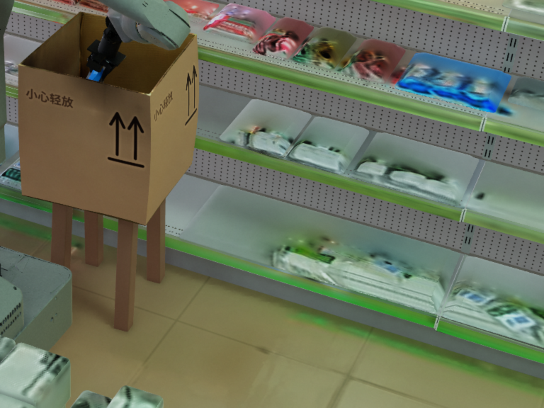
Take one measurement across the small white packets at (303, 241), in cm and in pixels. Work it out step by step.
Actual size: about 88.9 cm
Edge pixels: (198, 211), (448, 283)
Size in the image = sqrt((448 - 198)^2 + (283 - 211)^2) = 260 px
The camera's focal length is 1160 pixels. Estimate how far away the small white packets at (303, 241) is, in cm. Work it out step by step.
Depth = focal length * actual size / size in the image = 1160 * 88.9 / 260 = 396.6 cm
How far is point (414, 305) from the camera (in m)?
3.738
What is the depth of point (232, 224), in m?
3.983
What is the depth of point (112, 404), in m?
2.622
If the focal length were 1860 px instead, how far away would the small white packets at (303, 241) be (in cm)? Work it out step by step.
Depth = focal length * actual size / size in the image = 1860 * 88.9 / 260 = 636.0 cm
